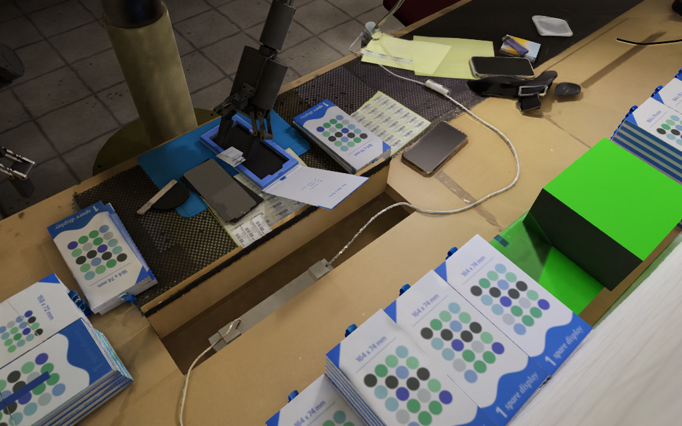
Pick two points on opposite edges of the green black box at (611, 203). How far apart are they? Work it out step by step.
True span ≈ 21.4 cm
Endpoints: (568, 258), (644, 162)
Span in the image = sqrt((644 - 568)^2 + (258 - 162)^2) = 122 px
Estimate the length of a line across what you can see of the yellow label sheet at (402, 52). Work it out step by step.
True span ≈ 20.8 cm
Endpoints: (366, 45), (442, 60)
Span in the image = sqrt((442 - 366)^2 + (60 - 45)^2) = 77 px
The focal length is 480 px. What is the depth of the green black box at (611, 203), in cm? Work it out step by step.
Distance = focal length * true span / span in the image = 480 * 21.4 / 122 = 84.2 cm
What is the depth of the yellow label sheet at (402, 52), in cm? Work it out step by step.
Distance = focal length * true span / span in the image = 480 * 20.8 / 77 = 129.7 cm
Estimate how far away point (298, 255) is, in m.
1.051
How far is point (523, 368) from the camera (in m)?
0.639
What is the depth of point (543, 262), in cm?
81.1
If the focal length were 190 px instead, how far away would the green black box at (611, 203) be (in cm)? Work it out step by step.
Distance = focal length * true span / span in the image = 190 * 21.4 / 122 = 33.3 cm
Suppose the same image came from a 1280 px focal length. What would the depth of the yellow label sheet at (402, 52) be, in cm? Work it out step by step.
Distance = focal length * true span / span in the image = 1280 * 20.8 / 77 = 345.8 cm
